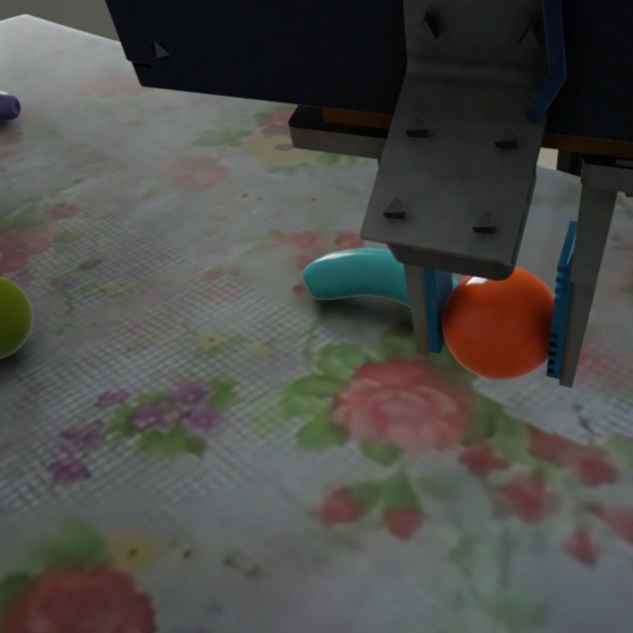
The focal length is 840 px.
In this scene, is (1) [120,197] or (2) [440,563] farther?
(1) [120,197]

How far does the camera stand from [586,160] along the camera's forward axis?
165mm

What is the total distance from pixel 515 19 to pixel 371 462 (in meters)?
0.160

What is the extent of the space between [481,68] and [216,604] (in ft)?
0.510

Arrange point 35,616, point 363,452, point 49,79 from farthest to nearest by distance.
point 49,79 → point 363,452 → point 35,616

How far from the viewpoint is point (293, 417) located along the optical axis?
0.945 feet

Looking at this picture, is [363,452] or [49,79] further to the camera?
[49,79]

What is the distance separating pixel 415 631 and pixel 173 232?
0.785 ft

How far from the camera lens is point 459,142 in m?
0.149

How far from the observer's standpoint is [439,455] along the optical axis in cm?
26.9

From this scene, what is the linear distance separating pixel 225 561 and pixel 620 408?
14.0 cm

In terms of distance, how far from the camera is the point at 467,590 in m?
0.227

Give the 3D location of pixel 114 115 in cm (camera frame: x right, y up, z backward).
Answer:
(-12.8, 12.8, -52.8)

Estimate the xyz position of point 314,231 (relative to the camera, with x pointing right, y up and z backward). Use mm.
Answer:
(-1, 40, -392)

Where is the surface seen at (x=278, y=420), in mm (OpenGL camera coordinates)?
(-13, -36, -287)

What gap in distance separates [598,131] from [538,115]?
0.016 meters

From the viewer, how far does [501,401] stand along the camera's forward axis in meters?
0.288

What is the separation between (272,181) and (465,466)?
0.725 ft

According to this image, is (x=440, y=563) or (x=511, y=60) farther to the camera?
(x=440, y=563)

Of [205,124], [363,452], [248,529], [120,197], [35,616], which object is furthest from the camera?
[205,124]

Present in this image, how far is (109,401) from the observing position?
299mm

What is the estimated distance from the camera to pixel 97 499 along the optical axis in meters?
0.262

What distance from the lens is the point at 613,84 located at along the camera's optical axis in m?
0.146
